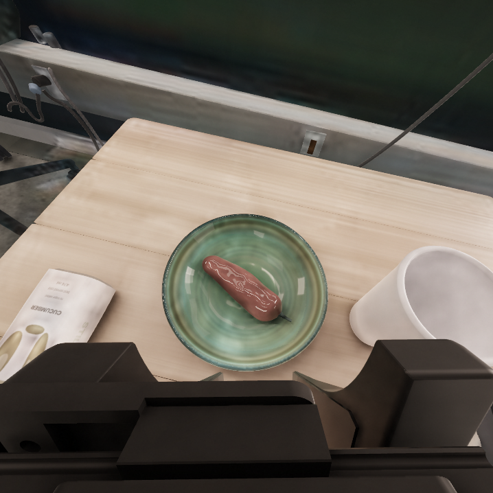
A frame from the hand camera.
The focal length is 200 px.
the surface at [238, 341] offset from the jaw tips along pointing direction: 9.1 cm
the red pepper located at [246, 296] forward distance from tips along the gripper's axis: 11.4 cm
fingertips → the surface at [248, 355]: 8.7 cm
left/right shift for the red pepper located at [246, 296]: left 1.4 cm
the surface at [238, 341] L/R of the gripper: left
